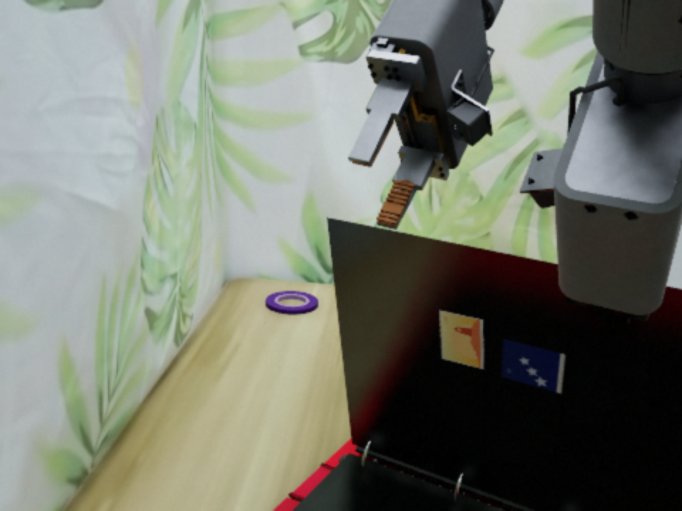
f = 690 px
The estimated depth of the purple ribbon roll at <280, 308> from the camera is 35 in.
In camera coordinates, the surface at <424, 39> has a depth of 17 in.
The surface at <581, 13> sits 35 in from the camera.
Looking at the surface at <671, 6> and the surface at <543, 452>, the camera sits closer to the surface at <671, 6>.
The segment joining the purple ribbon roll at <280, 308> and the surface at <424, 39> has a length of 20 in.
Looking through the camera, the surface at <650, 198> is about 10 in away.
